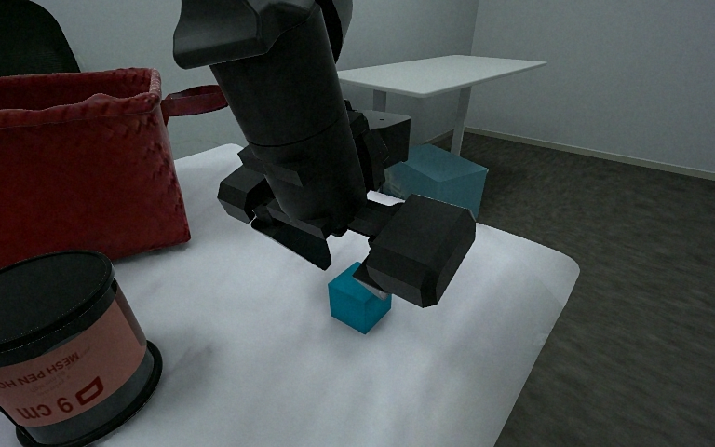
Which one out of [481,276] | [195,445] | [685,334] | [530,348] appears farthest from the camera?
[685,334]

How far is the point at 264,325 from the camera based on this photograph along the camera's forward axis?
1.016ft

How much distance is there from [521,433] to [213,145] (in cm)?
149.4

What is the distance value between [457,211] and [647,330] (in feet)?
4.818

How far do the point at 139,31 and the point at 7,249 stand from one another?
3.610 feet

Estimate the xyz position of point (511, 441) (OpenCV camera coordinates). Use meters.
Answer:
(0.408, 0.578, 0.891)

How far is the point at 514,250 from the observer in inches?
15.97

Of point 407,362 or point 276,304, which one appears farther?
point 276,304

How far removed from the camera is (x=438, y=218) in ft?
0.606

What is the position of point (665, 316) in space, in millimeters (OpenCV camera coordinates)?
(1152, 347, 1260)

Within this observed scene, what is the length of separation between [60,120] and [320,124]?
27.6 centimetres

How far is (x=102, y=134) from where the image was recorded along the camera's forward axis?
313mm

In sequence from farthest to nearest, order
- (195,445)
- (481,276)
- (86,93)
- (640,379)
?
1. (640,379)
2. (86,93)
3. (481,276)
4. (195,445)

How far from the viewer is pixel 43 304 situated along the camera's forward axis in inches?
7.76

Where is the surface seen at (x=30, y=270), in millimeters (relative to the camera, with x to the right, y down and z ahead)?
(-218, 31, 224)

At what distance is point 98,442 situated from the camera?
0.738ft

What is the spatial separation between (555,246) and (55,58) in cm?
201.1

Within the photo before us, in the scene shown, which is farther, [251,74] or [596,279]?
[596,279]

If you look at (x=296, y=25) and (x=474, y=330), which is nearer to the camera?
(x=296, y=25)

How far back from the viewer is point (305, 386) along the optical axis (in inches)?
10.18

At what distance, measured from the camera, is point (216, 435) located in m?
0.228

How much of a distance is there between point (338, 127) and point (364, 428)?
20.0cm

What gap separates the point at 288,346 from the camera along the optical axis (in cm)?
28.9
